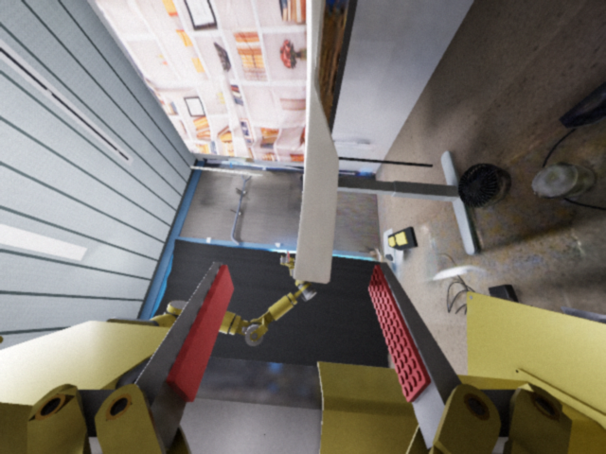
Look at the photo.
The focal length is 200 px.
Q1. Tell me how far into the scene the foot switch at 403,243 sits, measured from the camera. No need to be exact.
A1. 5 ft

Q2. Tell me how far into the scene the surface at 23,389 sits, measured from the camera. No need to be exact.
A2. 1 ft

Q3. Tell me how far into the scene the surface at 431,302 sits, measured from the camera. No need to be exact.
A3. 4 ft

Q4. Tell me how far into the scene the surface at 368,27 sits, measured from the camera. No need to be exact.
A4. 4 ft

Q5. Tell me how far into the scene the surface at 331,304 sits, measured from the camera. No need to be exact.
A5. 6 ft

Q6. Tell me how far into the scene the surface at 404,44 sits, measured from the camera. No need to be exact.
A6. 4 ft

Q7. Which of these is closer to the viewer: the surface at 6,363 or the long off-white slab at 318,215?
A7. the long off-white slab at 318,215

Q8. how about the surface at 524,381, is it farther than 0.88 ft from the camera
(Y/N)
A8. Y

